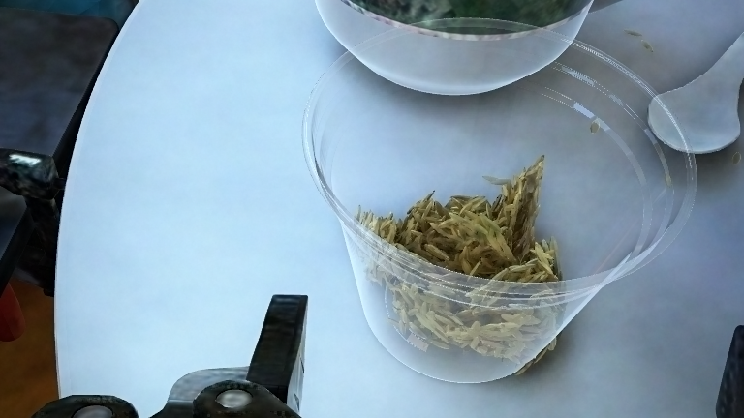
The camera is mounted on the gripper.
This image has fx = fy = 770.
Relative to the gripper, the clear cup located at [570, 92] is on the right.
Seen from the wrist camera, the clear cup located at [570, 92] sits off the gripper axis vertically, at 0.038 m up.
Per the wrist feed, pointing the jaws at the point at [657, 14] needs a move up.
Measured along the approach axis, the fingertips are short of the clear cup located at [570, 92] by 0.070 m.
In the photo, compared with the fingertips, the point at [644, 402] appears lower.
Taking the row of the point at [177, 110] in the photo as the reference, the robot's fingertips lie below it.
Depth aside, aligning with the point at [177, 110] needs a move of 0.105 m left and 0.018 m up.
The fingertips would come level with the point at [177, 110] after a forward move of 0.139 m.
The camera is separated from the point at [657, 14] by 0.360 m.
